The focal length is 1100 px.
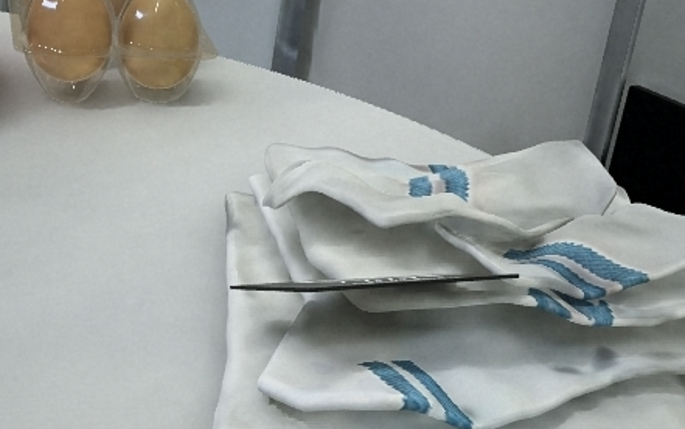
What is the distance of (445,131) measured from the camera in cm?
90.5

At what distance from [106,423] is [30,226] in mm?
133

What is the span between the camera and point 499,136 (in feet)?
2.814

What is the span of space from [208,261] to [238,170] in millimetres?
93

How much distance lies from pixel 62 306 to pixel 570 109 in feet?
1.632

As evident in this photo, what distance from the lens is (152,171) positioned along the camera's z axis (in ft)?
1.650

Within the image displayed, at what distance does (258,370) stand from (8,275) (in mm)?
115

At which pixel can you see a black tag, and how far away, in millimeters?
[292,288], 310 millimeters

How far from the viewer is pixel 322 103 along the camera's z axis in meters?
0.614

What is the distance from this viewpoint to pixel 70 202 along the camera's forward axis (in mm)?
464

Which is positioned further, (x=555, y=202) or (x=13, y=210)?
(x=13, y=210)

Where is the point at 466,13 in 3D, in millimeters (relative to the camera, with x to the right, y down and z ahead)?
(98, -158, 862)

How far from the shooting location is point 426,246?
38.8 centimetres

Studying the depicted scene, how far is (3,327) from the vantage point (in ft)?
1.227

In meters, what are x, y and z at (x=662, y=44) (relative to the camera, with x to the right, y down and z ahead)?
(0.209, -0.111, 0.712)

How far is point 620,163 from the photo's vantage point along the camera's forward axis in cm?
73.6

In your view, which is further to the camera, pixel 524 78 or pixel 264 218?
pixel 524 78
